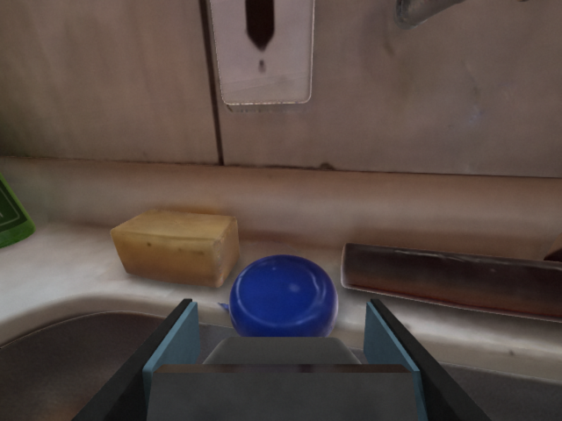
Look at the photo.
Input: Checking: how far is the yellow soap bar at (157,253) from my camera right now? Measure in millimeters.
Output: 165 millimeters
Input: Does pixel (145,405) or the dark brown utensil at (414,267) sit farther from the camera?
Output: The dark brown utensil at (414,267)
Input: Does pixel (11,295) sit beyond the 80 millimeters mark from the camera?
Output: Yep
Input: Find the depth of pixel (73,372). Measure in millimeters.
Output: 178 millimeters
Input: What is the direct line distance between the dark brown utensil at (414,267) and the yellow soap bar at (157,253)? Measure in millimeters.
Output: 189 millimeters
